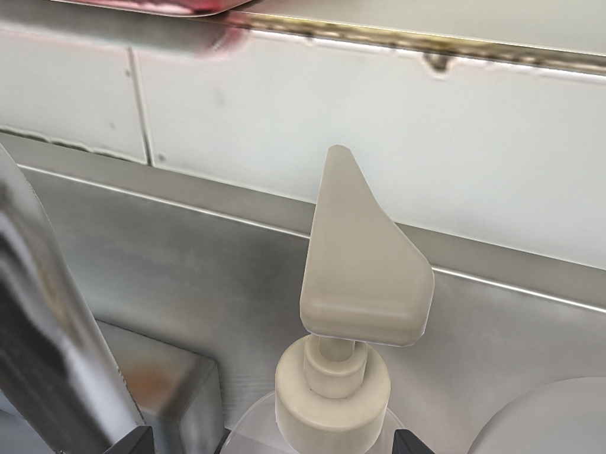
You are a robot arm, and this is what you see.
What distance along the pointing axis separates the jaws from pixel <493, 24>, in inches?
around 4.2 in

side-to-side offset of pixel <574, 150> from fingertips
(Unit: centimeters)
right: 9.9 cm

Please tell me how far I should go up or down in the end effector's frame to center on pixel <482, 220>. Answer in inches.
up: 0.9 in

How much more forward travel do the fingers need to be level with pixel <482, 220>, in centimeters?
around 9.2 cm

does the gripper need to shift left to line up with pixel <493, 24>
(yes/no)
no

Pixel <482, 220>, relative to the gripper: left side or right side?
right

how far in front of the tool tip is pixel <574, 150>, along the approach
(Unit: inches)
around 2.9 in

